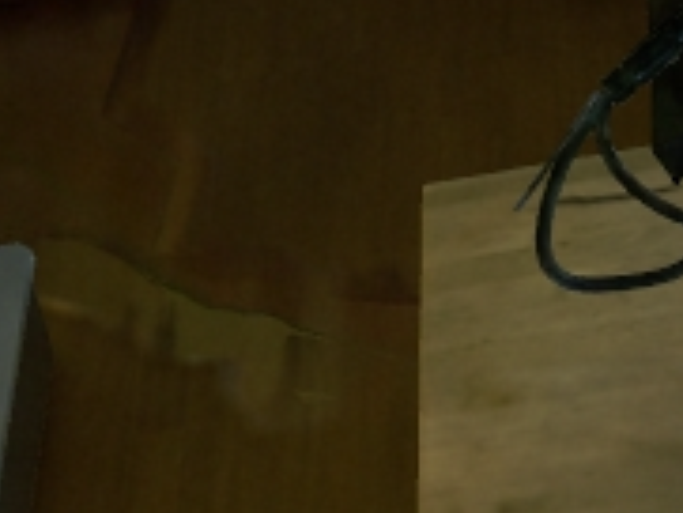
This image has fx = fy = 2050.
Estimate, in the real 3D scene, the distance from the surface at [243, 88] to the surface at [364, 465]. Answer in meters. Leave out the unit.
0.68

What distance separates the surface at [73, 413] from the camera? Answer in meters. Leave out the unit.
2.47

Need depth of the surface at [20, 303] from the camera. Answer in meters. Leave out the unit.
2.37

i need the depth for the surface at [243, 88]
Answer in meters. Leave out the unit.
2.77

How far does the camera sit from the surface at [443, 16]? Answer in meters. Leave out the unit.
2.75

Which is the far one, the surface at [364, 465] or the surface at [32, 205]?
surface at [32, 205]

